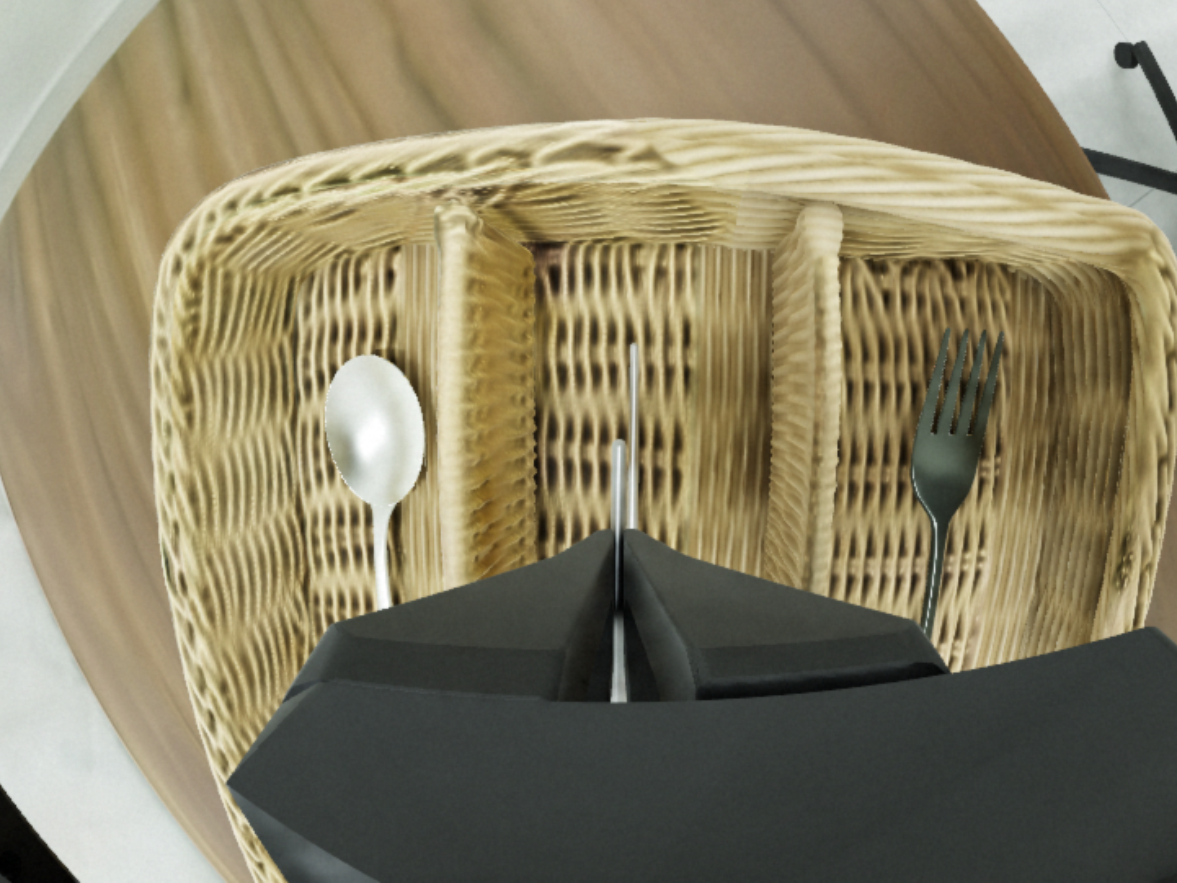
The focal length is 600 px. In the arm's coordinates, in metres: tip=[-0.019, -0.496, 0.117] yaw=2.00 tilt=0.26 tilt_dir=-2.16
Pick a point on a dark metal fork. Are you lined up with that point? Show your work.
Dark metal fork: pixel (939, 472)
Where the gripper would land: (650, 485)
Error right in the picture ≈ 0.093 m
Error up in the picture ≈ 0.005 m
Picture right, in the arm's axes = (cos(yaw), sin(yaw)) = (cos(2.00), sin(2.00)) = (-0.416, 0.909)
Picture up, in the arm's axes = (-sin(yaw), cos(yaw)) = (-0.909, -0.416)
Move = error right · picture right + error up · picture up = 0.093 · (-0.416, 0.909) + 0.005 · (-0.909, -0.416) = (-0.043, 0.082) m
Goal = tip + move = (-0.019, -0.496) + (-0.043, 0.082) = (-0.062, -0.414) m
Length of the move = √((-0.043)² + 0.082²) = 0.093 m
Lined up (within 0.02 m)? 0.093 ≥ 0.02, so no
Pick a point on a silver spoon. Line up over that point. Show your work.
Silver spoon: pixel (394, 425)
Where the gripper would land: (650, 485)
Error right in the picture ≈ -0.087 m
Error up in the picture ≈ 0.019 m
Picture right, in the arm's axes = (cos(yaw), sin(yaw)) = (cos(2.00), sin(2.00)) = (-0.416, 0.909)
Picture up, in the arm's axes = (-sin(yaw), cos(yaw)) = (-0.909, -0.416)
Move = error right · picture right + error up · picture up = -0.087 · (-0.416, 0.909) + 0.019 · (-0.909, -0.416) = (0.019, -0.087) m
Goal = tip + move = (-0.019, -0.496) + (0.019, -0.087) = (0.000, -0.583) m
Length of the move = √(0.019² + (-0.087)²) = 0.089 m
Already lined up (within 0.02 m)? 0.089 ≥ 0.02, so no
